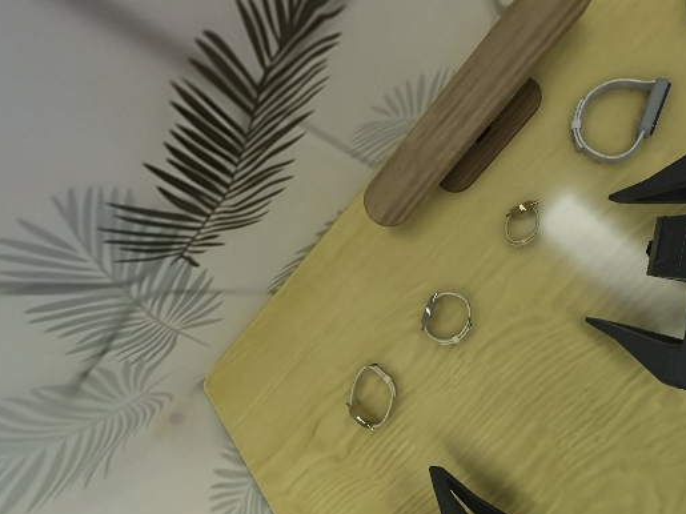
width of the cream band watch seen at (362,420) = 2.0 inches
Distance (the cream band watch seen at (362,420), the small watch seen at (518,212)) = 10.3 inches
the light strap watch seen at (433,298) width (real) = 1.9 inches
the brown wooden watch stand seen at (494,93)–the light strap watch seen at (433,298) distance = 7.5 inches
